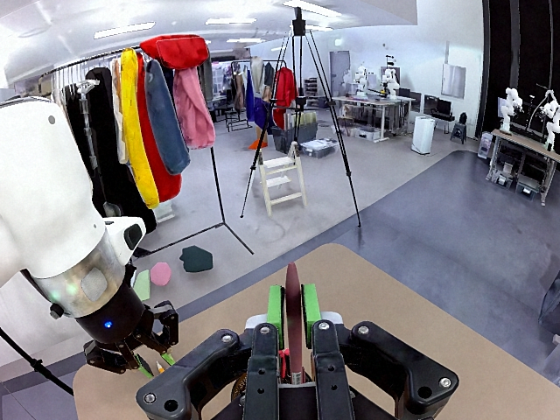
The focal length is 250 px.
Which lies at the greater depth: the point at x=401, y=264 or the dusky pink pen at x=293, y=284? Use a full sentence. Between the point at x=401, y=264 and the dusky pink pen at x=293, y=284, the more distant from the lens is the point at x=401, y=264.
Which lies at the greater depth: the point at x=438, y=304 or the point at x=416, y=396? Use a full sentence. Between the point at x=438, y=304 and the point at x=416, y=396, the more distant from the lens is the point at x=438, y=304.
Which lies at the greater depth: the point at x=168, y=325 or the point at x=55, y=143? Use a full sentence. Between the point at x=168, y=325 and the point at x=55, y=143, the more distant from the lens is the point at x=168, y=325.
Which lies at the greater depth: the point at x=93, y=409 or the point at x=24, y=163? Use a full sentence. Between the point at x=93, y=409 and the point at x=24, y=163, the more distant from the lens is the point at x=93, y=409.
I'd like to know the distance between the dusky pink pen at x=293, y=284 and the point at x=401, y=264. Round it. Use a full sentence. As the crow flies, the dusky pink pen at x=293, y=284 to the point at x=401, y=264 is 1.73 metres.
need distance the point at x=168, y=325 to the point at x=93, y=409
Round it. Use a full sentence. The point at x=93, y=409 lies at a distance from the point at x=168, y=325 of about 0.23 metres.
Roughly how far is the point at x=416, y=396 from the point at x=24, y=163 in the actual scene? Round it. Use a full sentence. distance from the point at x=416, y=396 to the point at x=24, y=163 is roughly 0.23 metres
